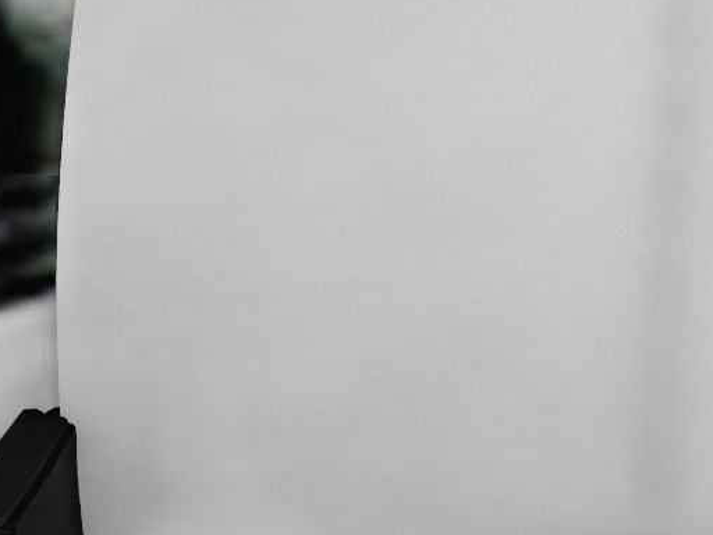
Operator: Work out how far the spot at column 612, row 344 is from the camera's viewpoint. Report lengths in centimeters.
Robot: Around 9.0cm.
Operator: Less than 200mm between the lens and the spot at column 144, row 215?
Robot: yes
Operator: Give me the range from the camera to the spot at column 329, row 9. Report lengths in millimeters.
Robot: Around 101mm.
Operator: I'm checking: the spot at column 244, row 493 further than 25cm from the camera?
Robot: no
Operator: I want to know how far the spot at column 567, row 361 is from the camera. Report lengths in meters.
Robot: Depth: 0.091m.
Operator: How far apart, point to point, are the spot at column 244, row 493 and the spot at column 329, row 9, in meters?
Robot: Around 0.051m, point to point.
